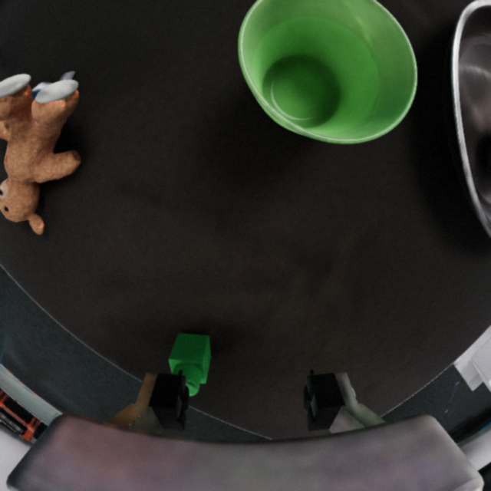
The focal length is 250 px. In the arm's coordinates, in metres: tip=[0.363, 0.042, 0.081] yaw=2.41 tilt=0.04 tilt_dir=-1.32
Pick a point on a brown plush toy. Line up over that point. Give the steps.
Brown plush toy: pixel (28, 162)
Spot straight below the gripper: (250, 259)
Error right in the image ≈ -0.165 m
Error up in the image ≈ 0.092 m
Image right, in the arm's axes = (cos(yaw), sin(yaw)) = (cos(2.41), sin(2.41)) = (-0.744, 0.668)
Image up, in the arm's axes = (-sin(yaw), cos(yaw)) = (-0.668, -0.744)
Move = error right * image right + error up * image up = -0.165 * (-0.744, 0.668) + 0.092 * (-0.668, -0.744) = (0.061, -0.179) m
New position = tip + move = (0.363, 0.042) + (0.061, -0.179) = (0.424, -0.137) m
Length of the move = sqrt(0.061^2 + (-0.179)^2) = 0.189 m
Lined up to begin with (within 0.02 m)? 0.189 >= 0.02, so no
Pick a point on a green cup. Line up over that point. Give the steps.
Green cup: pixel (311, 59)
Spot straight below the gripper: (250, 259)
Error right in the image ≈ 0.042 m
Error up in the image ≈ 0.149 m
Image right, in the arm's axes = (cos(yaw), sin(yaw)) = (cos(2.41), sin(2.41)) = (-0.744, 0.668)
Image up, in the arm's axes = (-sin(yaw), cos(yaw)) = (-0.668, -0.744)
Move = error right * image right + error up * image up = 0.042 * (-0.744, 0.668) + 0.149 * (-0.668, -0.744) = (-0.131, -0.083) m
New position = tip + move = (0.363, 0.042) + (-0.131, -0.083) = (0.232, -0.041) m
Length of the move = sqrt((-0.131)^2 + (-0.083)^2) = 0.155 m
Lined up to begin with (within 0.02 m)? 0.155 >= 0.02, so no
